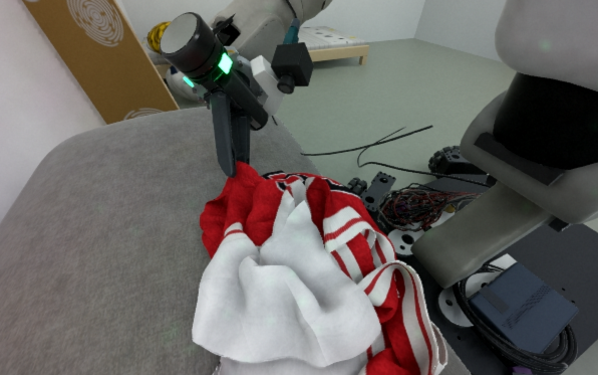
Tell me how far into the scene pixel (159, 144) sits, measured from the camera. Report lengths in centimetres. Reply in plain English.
Seen from the camera, pixel (159, 144) lies at a depth of 40cm.
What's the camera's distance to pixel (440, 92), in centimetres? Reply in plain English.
From where the picture was taken, pixel (440, 92) is about 160cm away.
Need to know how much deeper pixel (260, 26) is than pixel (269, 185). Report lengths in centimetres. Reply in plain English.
Along the optical axis, pixel (260, 26) is offset behind pixel (269, 185) by 4cm.
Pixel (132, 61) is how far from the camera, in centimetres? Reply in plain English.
Relative to the camera, pixel (132, 61) sits at a depth of 79cm.
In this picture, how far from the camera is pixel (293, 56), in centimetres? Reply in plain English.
Relative to the camera, pixel (293, 56) sits at a depth of 20cm.
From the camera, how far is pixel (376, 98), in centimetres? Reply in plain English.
From the viewpoint of this photo, pixel (376, 98) is 153cm away.
